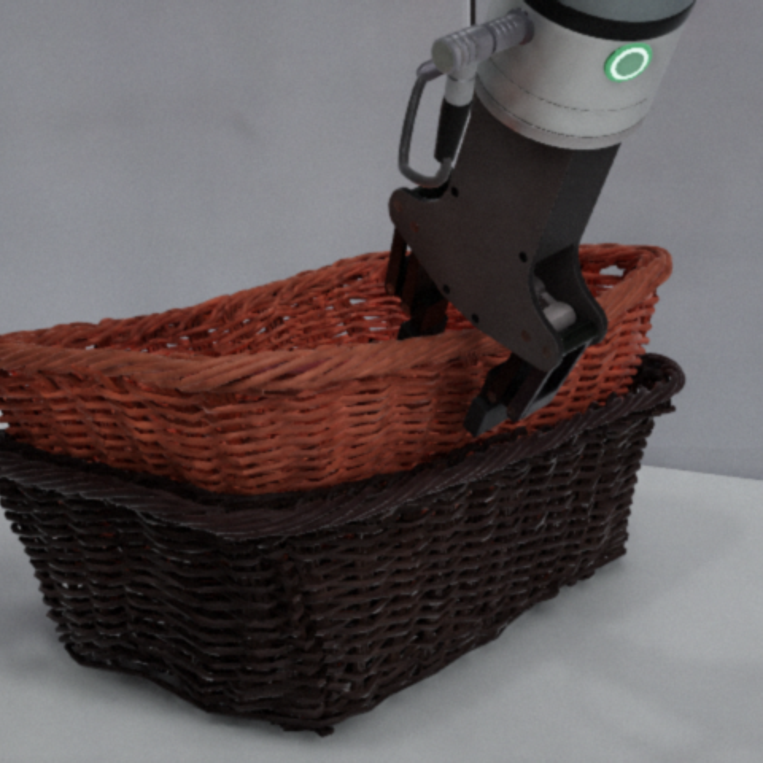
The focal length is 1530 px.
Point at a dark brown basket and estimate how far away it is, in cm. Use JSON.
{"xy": [542, 530], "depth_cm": 65.9}
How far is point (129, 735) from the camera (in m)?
0.582
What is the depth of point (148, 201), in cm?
101.2
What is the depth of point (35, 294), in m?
1.077
